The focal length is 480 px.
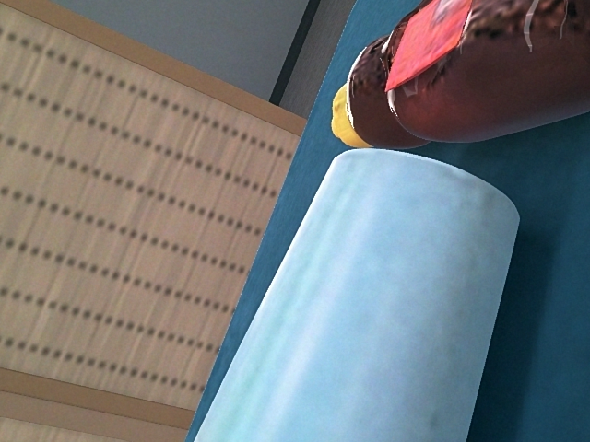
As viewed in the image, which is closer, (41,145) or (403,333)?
(403,333)

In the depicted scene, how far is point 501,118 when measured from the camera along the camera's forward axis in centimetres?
15.2

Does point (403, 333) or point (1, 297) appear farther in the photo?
point (1, 297)

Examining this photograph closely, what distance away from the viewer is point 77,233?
1.972 ft

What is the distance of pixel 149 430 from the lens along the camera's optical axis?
0.65 m

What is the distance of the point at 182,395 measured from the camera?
66.9 centimetres

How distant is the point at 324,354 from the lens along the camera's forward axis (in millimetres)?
127

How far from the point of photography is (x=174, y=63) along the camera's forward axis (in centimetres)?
61.9

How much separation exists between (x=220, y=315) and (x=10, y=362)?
0.26 meters

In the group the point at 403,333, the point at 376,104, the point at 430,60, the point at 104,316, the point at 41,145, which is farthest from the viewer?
the point at 104,316

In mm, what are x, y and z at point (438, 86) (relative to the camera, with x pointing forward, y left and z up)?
(160, -47, 45)

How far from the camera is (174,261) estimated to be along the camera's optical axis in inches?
25.46

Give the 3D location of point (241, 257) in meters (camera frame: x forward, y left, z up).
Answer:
(0.679, 0.076, -0.051)

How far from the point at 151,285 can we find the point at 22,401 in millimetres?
203

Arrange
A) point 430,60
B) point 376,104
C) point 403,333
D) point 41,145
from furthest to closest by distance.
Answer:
1. point 41,145
2. point 376,104
3. point 430,60
4. point 403,333

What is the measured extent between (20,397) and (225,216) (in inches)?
13.20

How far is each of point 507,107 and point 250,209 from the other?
54.6cm

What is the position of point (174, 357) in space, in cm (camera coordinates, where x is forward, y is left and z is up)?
(66.0, 16.4, -18.7)

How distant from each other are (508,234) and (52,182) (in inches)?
22.48

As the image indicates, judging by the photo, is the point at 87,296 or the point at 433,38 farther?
the point at 87,296

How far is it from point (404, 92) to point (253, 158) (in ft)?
1.65

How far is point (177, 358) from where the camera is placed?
26.04 inches

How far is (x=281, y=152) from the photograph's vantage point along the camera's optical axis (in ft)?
2.25
